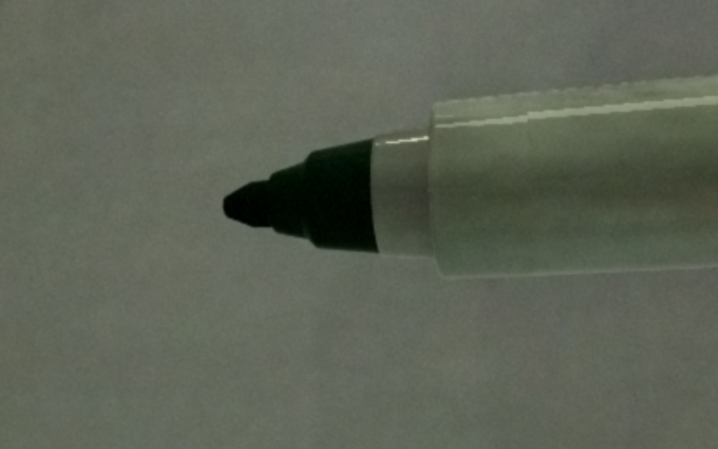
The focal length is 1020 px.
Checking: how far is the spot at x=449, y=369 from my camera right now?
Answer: 18.0 centimetres
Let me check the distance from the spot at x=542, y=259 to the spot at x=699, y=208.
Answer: 1.4 centimetres
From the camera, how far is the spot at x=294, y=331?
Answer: 18.4 centimetres
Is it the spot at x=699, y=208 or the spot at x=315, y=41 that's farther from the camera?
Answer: The spot at x=315, y=41
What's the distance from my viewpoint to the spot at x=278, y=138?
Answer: 20.5 centimetres
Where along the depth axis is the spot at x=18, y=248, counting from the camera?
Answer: 19.2 centimetres
